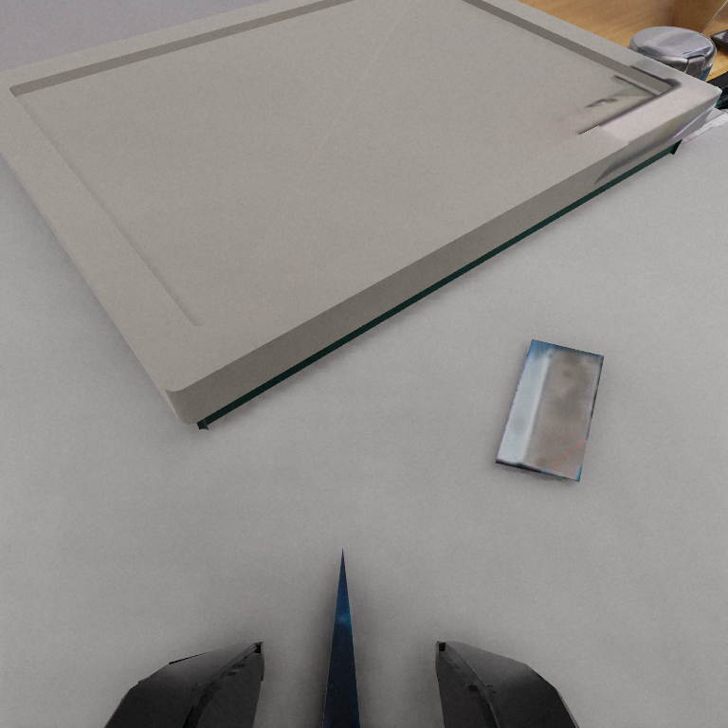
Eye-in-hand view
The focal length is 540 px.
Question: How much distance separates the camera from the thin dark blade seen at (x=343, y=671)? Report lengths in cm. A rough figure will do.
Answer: approximately 9 centimeters

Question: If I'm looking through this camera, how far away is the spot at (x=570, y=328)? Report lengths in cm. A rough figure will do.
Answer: approximately 15 centimeters

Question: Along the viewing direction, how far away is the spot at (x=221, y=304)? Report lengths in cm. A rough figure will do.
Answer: approximately 12 centimeters

